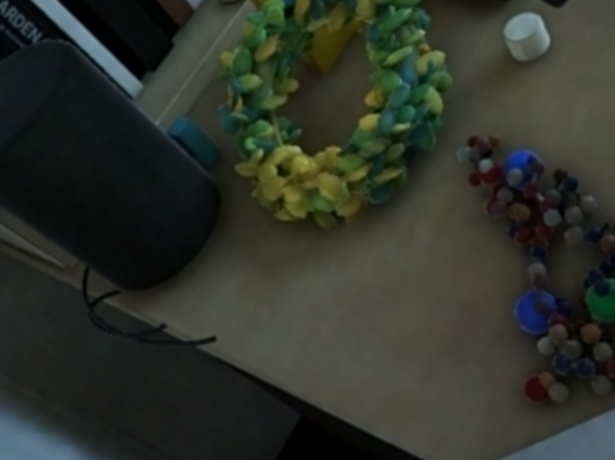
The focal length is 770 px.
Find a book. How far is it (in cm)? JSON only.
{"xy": [86, 44], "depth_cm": 63.8}
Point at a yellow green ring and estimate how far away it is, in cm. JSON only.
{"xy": [380, 167], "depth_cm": 47.6}
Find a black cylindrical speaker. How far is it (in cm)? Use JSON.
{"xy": [39, 108], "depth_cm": 44.7}
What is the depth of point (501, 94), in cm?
50.5
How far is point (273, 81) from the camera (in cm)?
55.5
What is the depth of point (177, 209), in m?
0.527
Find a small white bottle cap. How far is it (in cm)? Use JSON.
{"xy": [526, 31], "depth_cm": 49.9}
